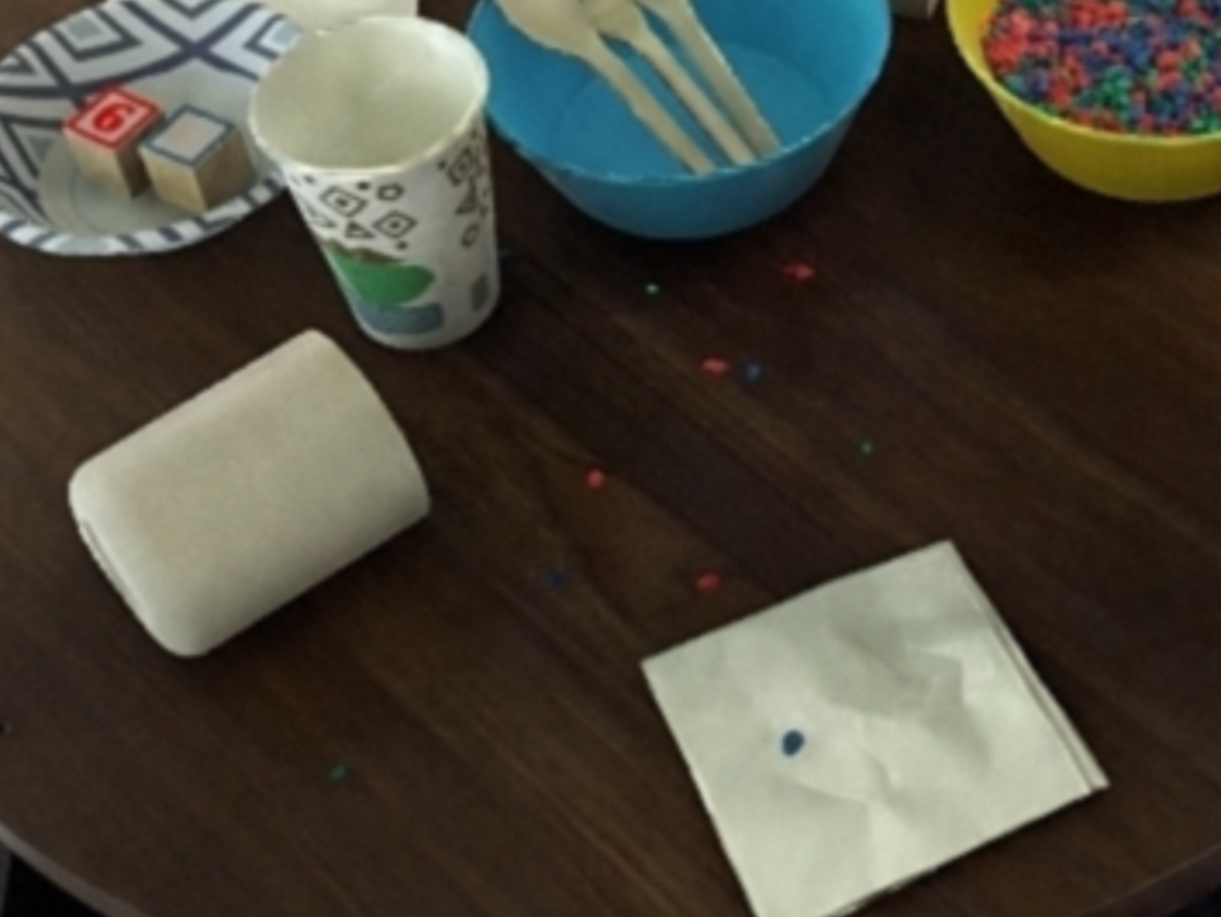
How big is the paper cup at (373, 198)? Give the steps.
True size ~ 12.9 cm
Edge pixels: (364, 17), (381, 340)
Size in the image = sqrt((381 - 364)**2 + (340 - 17)**2) = 323 px
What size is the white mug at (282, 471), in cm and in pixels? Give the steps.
True size ~ 12.0 cm
Edge pixels: (110, 579), (386, 407)
Size in the image = sqrt((386 - 110)**2 + (579 - 407)**2) = 325 px
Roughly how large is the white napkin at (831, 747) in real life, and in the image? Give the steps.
True size ~ 12.1 cm
Edge pixels: (707, 804), (1027, 658)
Size in the image = sqrt((1027 - 707)**2 + (804 - 658)**2) = 352 px
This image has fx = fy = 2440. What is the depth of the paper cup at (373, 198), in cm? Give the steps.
Distance from the camera = focal length * true size / size in the image = 2440 * 12.9 / 323 = 97.4 cm
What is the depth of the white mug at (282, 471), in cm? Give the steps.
Distance from the camera = focal length * true size / size in the image = 2440 * 12.0 / 325 = 90.1 cm
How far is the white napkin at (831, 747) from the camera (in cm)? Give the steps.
Distance from the camera = focal length * true size / size in the image = 2440 * 12.1 / 352 = 83.9 cm
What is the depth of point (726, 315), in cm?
98.6
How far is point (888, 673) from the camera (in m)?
0.86
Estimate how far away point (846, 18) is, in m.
1.04
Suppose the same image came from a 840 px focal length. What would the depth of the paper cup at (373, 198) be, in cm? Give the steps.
Distance from the camera = focal length * true size / size in the image = 840 * 12.9 / 323 = 33.5 cm
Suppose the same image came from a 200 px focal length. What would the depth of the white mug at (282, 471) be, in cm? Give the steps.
Distance from the camera = focal length * true size / size in the image = 200 * 12.0 / 325 = 7.4 cm
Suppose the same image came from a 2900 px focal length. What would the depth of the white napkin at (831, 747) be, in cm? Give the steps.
Distance from the camera = focal length * true size / size in the image = 2900 * 12.1 / 352 = 99.7 cm
